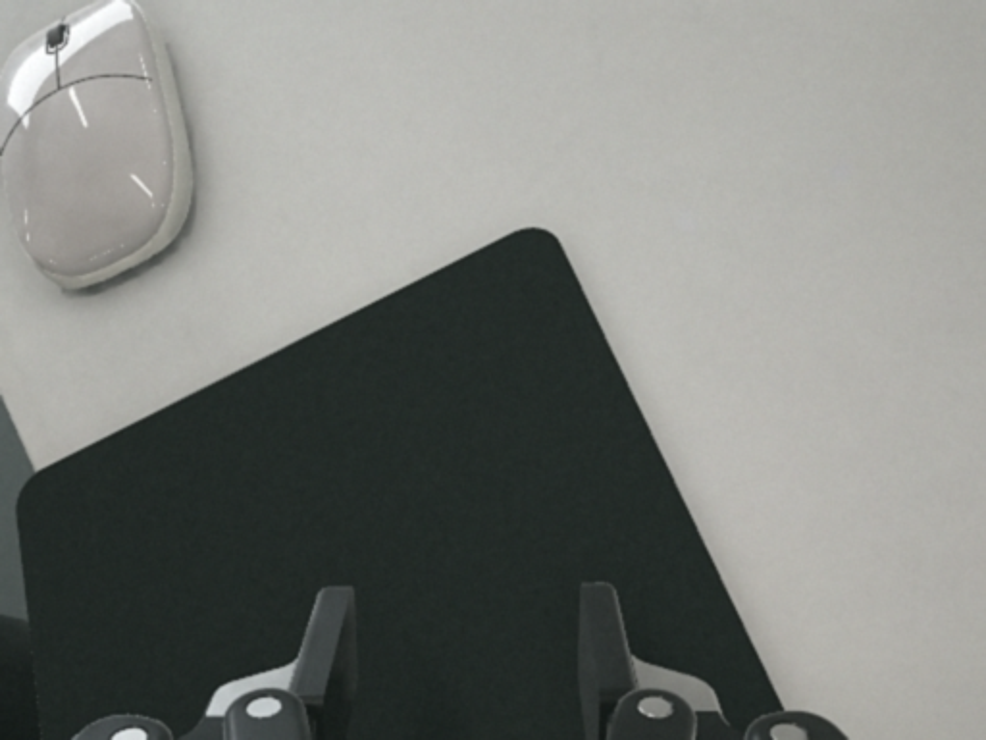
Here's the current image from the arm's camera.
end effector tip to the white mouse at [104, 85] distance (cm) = 21.8
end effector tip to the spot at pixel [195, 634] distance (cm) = 8.9
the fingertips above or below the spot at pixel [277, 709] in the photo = above
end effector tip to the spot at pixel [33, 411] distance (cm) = 17.0
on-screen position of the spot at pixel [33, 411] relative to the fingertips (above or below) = above
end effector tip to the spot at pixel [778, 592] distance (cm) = 6.9
